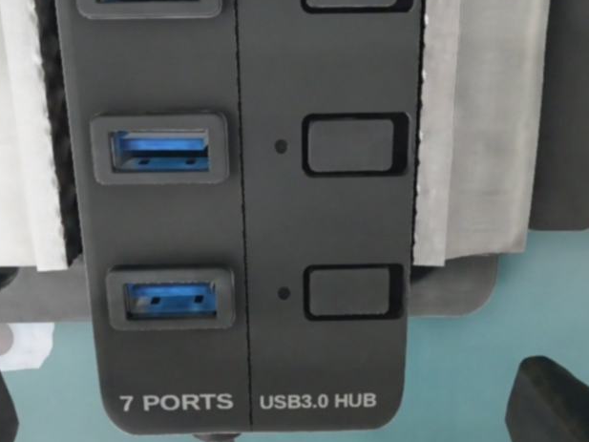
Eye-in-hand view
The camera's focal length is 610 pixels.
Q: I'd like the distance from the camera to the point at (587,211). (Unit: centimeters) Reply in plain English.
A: 9.0 cm or so.
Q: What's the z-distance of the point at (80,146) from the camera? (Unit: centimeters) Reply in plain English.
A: The point at (80,146) sits about 7.9 cm away.
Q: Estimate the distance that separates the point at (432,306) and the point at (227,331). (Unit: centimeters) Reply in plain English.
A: Estimated: 6.5 cm.
